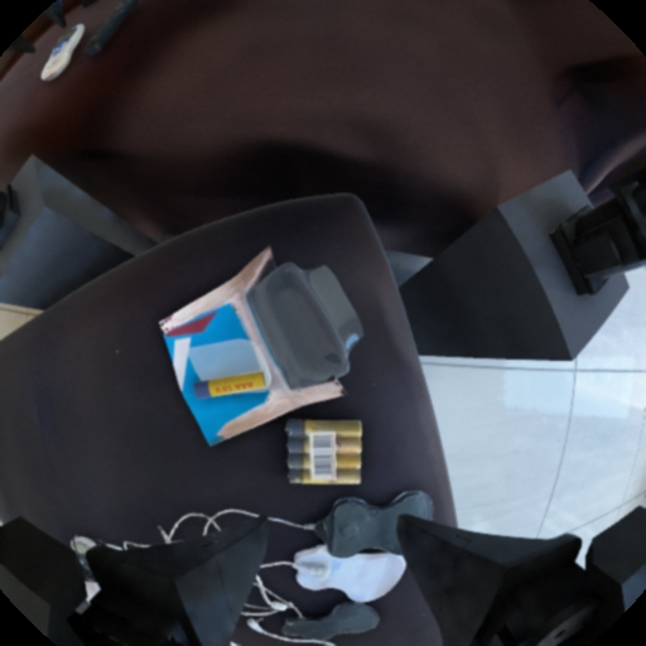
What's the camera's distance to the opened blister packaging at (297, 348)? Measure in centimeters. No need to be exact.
14 centimeters
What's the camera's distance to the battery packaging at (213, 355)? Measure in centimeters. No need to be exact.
16 centimeters
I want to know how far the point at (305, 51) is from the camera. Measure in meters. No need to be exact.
0.26 meters
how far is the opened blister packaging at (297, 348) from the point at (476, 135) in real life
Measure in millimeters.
347 millimeters
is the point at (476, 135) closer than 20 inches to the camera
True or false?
true
